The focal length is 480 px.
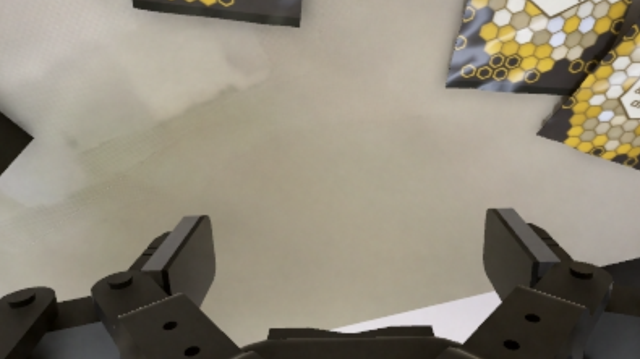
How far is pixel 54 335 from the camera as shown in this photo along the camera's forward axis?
0.332ft

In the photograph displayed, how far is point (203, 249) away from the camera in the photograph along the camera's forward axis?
5.63 inches

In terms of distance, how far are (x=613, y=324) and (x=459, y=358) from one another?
0.050m

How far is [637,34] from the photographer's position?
0.212 meters

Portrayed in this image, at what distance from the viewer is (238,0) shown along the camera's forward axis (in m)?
0.214

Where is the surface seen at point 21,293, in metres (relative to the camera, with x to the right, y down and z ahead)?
(-0.062, 0.024, 0.103)

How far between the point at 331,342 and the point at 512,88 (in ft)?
0.637

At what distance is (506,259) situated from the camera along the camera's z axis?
0.422ft

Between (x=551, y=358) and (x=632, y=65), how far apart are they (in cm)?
20.7

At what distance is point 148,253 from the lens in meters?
0.133

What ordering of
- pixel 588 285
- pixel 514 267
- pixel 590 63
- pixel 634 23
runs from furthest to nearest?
pixel 590 63, pixel 634 23, pixel 514 267, pixel 588 285

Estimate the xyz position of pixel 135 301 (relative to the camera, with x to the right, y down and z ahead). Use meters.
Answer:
(-0.038, 0.025, 0.101)

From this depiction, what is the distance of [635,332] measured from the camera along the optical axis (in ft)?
0.316

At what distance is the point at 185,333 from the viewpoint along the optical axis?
0.081 meters

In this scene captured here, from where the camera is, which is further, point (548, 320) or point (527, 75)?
point (527, 75)

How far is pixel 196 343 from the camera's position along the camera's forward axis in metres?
0.079

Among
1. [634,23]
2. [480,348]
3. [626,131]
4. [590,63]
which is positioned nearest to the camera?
[480,348]

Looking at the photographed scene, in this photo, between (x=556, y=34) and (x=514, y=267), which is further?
(x=556, y=34)

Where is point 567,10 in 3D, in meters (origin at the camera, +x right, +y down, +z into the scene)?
(0.111, -0.076, 0.209)

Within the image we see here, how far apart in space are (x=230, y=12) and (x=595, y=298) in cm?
18.5

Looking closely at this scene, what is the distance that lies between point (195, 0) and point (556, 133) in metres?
0.196

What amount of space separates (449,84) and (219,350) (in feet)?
0.638

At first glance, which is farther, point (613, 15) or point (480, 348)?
point (613, 15)
